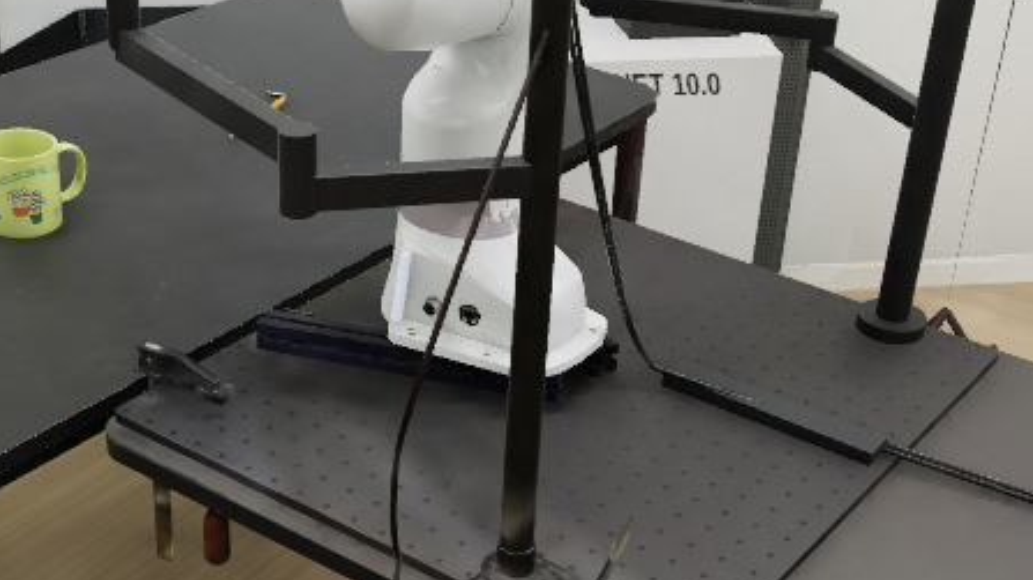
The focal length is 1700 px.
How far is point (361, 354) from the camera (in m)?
1.637
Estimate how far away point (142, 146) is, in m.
2.111
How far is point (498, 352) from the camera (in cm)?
158.6
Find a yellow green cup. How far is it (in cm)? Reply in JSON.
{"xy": [17, 202], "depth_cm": 185.8}
